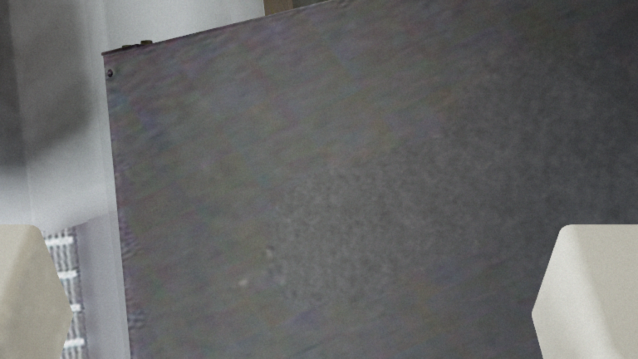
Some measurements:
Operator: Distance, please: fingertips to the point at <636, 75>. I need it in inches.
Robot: ~17.7 in
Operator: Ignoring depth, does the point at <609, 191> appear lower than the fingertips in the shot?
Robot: no
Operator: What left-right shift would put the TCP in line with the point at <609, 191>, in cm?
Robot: 20.8 cm to the right
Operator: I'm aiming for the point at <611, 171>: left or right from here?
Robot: right
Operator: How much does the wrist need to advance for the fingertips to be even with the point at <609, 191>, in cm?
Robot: ~29.4 cm
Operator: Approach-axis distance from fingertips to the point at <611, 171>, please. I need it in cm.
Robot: ~30.2 cm
